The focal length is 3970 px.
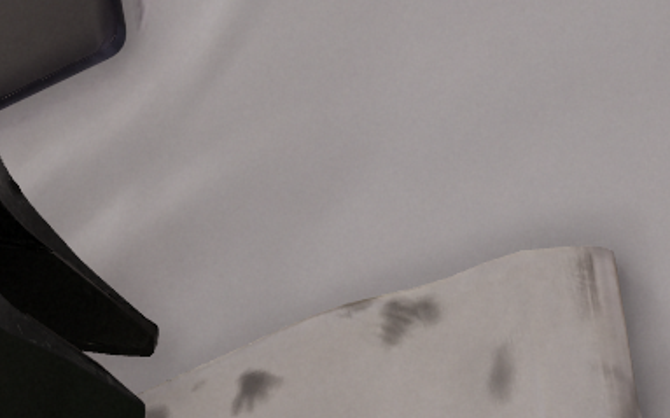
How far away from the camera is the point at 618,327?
4.382ft

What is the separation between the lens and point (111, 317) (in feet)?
4.617

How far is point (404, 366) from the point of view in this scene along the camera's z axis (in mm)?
1357

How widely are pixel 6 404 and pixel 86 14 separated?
0.198 meters

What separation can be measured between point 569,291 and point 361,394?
0.269 ft

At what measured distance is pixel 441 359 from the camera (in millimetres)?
1352

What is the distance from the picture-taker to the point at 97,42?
1500mm

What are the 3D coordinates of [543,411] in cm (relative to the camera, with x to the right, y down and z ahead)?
(6.9, 6.8, 132.2)

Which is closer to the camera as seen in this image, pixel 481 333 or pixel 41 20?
pixel 481 333

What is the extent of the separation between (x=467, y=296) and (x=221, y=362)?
3.95 inches

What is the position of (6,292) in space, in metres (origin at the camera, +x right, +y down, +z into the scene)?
(-0.116, 0.030, 1.403)

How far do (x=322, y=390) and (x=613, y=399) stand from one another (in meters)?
0.109

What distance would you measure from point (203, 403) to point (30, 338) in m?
0.076

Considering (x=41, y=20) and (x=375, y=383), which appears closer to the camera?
(x=375, y=383)

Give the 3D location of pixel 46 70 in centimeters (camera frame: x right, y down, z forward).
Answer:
(-11.0, -5.2, 150.8)

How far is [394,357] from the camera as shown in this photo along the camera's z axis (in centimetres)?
136.0

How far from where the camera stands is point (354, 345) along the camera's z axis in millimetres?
1369

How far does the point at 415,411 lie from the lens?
1352 mm

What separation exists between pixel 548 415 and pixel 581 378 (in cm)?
1.7

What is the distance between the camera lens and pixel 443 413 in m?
1.347
